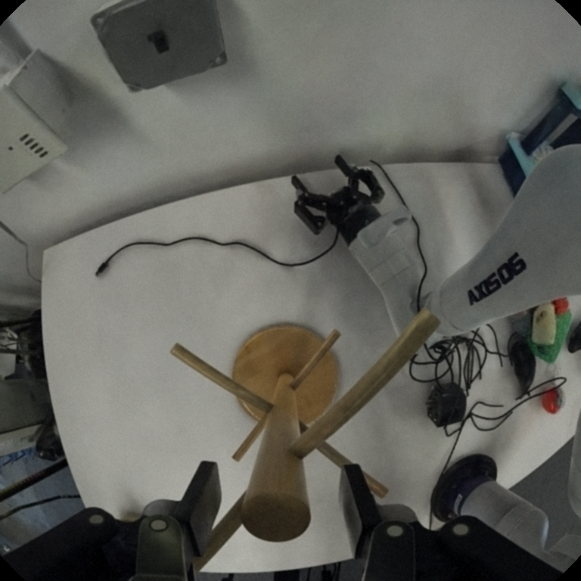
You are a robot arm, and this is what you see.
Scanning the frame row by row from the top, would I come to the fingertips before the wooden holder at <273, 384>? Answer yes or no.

No

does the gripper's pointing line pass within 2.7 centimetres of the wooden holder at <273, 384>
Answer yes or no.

No

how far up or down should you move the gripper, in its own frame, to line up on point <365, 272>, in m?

0.121 metres up

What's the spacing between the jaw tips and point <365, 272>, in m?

0.381 metres

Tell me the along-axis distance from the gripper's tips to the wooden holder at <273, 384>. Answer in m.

0.297 metres

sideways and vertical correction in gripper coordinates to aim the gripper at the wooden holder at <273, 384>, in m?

0.022 metres to the left; 0.052 metres down

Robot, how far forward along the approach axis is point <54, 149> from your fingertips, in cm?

7.8 centimetres

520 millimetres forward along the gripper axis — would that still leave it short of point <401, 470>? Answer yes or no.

No

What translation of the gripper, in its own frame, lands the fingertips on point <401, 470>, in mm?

198 millimetres to the right; 227 millimetres down; 286 millimetres forward

